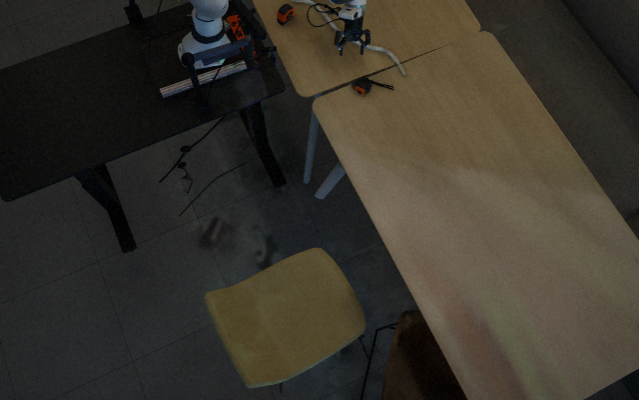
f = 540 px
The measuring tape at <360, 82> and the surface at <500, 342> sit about 4 feet from each other.
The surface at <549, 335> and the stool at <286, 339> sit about 3 feet from each other.
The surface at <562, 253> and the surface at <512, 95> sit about 2 feet from each other.
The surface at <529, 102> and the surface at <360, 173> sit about 3 feet from each other.
